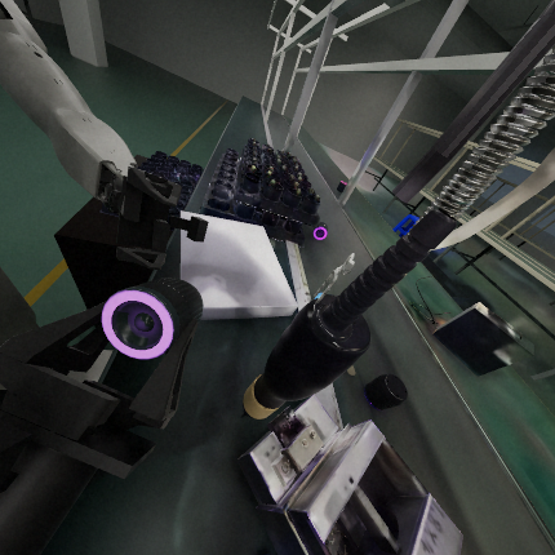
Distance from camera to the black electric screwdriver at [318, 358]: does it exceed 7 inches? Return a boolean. false
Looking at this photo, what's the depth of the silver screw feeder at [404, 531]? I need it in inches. 6.9 inches
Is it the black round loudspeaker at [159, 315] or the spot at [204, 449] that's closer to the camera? the black round loudspeaker at [159, 315]
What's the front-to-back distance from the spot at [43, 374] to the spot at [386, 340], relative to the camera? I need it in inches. 18.4 inches
